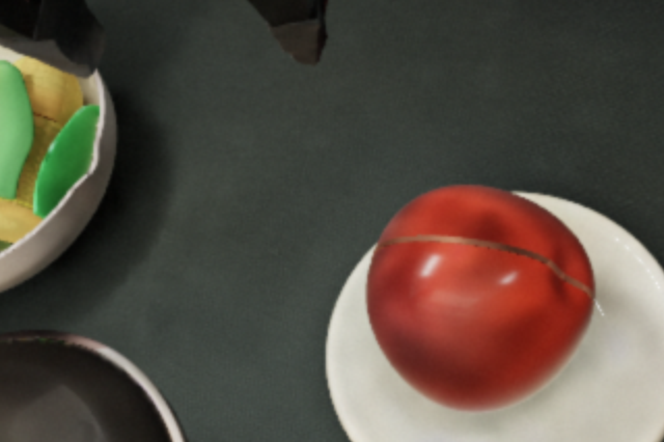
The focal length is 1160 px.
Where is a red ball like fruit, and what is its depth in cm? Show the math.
Location: (430, 328)
Opposite edges: (367, 308), (576, 350)
Size in pixels = √((576 − 367)² + (350 − 308)²) = 213 px
Physical size ≈ 5.3 cm
Distance = focal length × physical size / size in pixels = 1160 × 5.3 / 213 = 28.9 cm
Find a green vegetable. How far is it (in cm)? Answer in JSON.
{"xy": [11, 113], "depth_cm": 40.9}
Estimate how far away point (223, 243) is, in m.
0.400
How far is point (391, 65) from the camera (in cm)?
42.1
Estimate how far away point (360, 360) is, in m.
0.345
